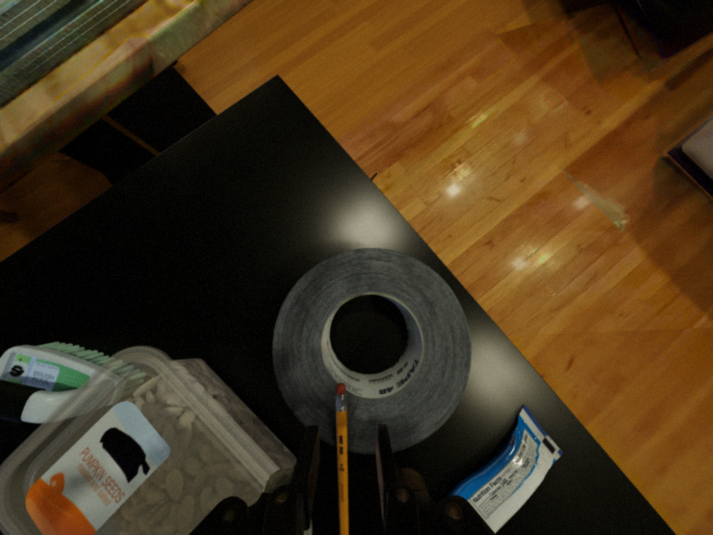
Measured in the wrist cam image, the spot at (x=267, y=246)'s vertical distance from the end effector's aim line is 12.3 cm up.
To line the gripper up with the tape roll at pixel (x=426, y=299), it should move 6.1 cm to the right and 7.8 cm up.
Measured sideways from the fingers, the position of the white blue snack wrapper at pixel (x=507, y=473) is 13.5 cm to the right.
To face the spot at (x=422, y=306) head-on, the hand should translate 5.7 cm to the right and 7.2 cm up.
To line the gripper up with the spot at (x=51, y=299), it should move 30.1 cm to the left and 7.0 cm up.
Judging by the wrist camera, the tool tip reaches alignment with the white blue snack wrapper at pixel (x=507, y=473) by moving down.
